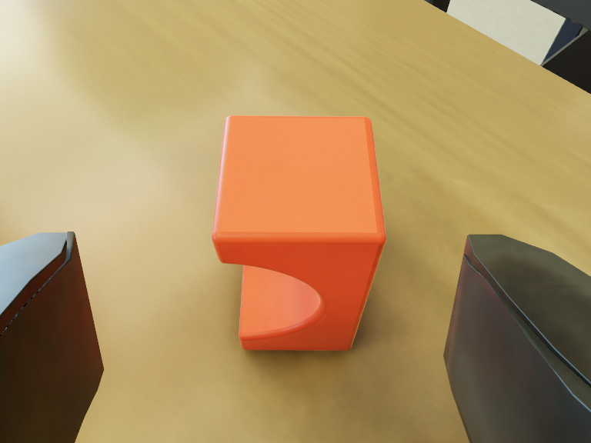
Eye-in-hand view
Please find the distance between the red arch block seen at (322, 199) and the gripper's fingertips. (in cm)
About 2.1 centimeters.

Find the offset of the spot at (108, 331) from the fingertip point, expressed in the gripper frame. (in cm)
4.8 centimeters to the left, 3.8 centimeters down, 4.7 centimeters forward.

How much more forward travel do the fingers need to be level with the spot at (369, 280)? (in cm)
About 1.8 centimeters.

